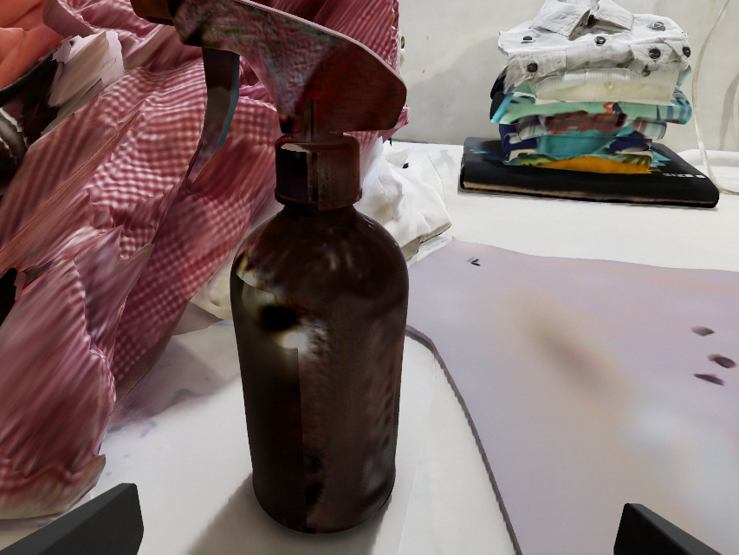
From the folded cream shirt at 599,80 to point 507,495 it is 551 millimeters.
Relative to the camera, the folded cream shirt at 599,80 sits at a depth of 613 millimeters.
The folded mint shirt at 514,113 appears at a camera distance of 650 millimeters.
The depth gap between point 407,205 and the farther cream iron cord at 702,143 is 262 millimeters.
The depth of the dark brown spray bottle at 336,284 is 169 millimeters.
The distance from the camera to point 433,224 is 507 millimeters.
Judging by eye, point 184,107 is 273 millimeters from the camera.
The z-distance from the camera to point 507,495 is 239 millimeters.
